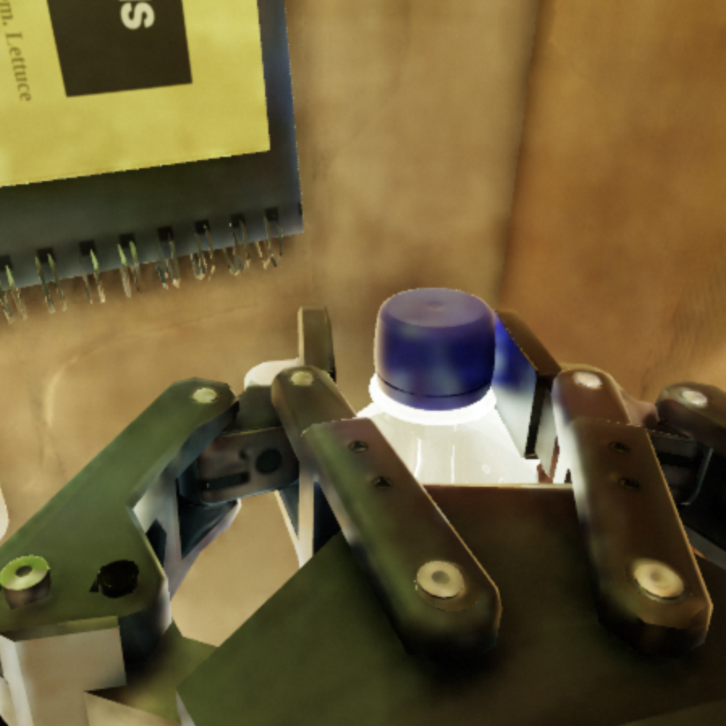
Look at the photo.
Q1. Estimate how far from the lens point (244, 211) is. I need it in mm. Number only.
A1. 148

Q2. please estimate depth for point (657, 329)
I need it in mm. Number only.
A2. 156

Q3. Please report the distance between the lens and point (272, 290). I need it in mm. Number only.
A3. 172

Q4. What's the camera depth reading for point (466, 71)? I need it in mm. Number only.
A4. 170

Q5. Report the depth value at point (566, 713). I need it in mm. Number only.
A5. 70

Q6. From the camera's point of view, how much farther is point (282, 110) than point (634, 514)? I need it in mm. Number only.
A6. 54

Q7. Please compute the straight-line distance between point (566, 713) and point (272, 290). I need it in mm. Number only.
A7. 125

